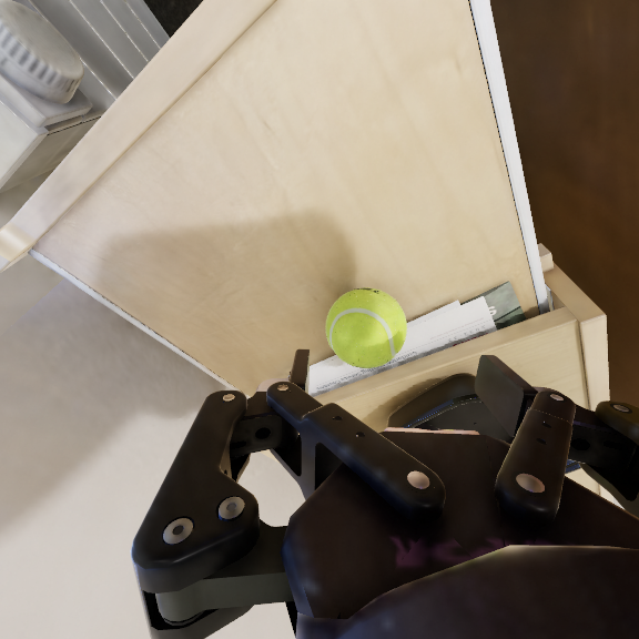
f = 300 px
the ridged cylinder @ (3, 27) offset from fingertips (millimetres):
left 284, then up 213, then forward 130
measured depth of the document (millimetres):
282
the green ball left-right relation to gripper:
left
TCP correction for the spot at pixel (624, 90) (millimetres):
right 218, then up 179
